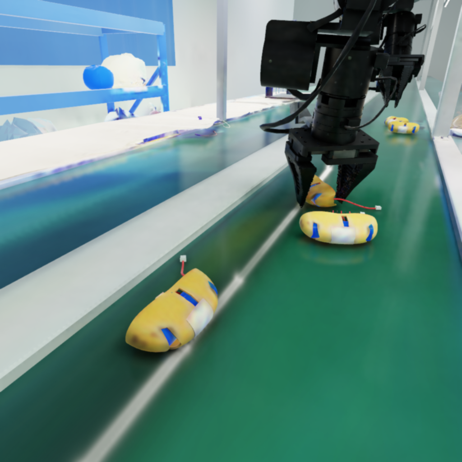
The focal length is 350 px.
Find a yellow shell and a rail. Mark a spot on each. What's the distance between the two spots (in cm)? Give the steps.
Yellow shell: pixel (332, 229), depth: about 39.3 cm
Rail: pixel (162, 234), depth: about 39.9 cm
Gap in the image plane: about 19.2 cm
Depth gap = 39.9 - 39.3 = 0.6 cm
Distance = sqrt(gap in the image plane^2 + depth gap^2) = sqrt(19.2^2 + 0.6^2) = 19.2 cm
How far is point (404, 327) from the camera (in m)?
0.279
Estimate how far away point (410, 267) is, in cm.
36.2
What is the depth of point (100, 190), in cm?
56.6
